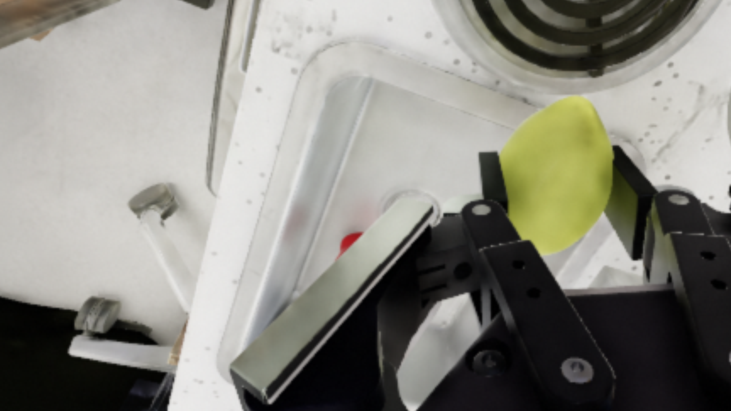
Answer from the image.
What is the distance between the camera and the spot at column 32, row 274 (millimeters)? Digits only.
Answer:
1125
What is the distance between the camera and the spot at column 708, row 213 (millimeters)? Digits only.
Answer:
110
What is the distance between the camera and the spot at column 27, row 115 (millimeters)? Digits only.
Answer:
905
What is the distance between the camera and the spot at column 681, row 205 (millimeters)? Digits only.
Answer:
106
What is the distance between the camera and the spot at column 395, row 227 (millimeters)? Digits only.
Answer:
111
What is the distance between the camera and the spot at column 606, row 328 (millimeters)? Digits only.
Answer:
83
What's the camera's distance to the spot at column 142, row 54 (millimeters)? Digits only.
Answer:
819
